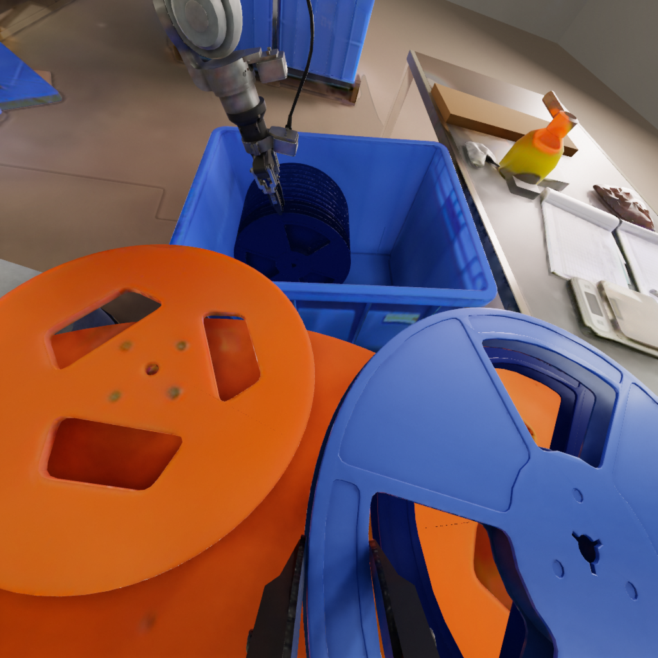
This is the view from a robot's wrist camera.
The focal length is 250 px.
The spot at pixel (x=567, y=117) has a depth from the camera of 0.598 metres.
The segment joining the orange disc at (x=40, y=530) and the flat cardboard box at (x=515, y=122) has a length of 1.370 metres.
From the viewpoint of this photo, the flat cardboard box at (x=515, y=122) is 0.872 metres away.
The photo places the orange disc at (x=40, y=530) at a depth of 0.159 metres.
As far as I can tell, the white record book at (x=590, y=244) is 0.639 metres from the camera.
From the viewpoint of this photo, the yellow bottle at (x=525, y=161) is 0.661 metres away.
